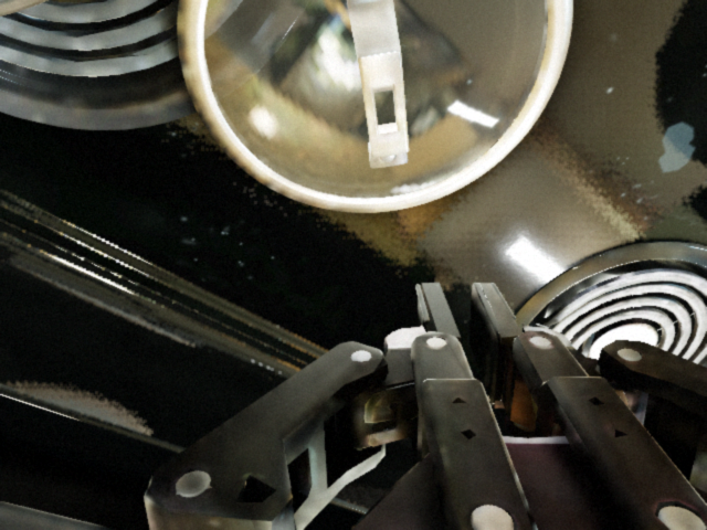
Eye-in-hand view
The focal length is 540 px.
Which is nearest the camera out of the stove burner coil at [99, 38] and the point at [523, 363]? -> the point at [523, 363]
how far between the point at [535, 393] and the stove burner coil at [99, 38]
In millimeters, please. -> approx. 233 millimetres
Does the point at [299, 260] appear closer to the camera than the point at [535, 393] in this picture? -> nope
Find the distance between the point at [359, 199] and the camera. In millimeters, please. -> approx. 305 millimetres
